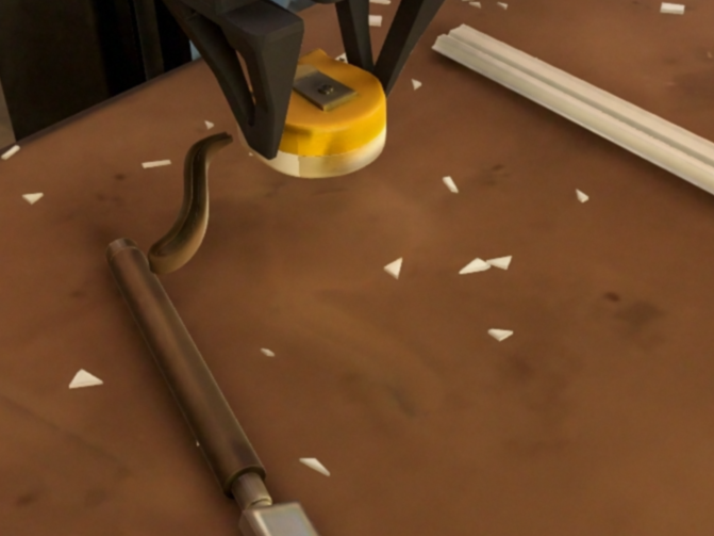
Given point (657,261) and point (123,74), the farther one from the lens is point (123,74).
Of point (530,338) and point (500,202), the one sitting further away is point (500,202).
The estimated depth of point (453,360) from the camera is 39 centimeters.
Point (382,83) lies at roughly 45 centimeters from the camera.
In camera coordinates, point (51,431) has a depth of 37 centimeters.
The vector from point (530,338) to point (123,74) has a length of 47 centimeters.
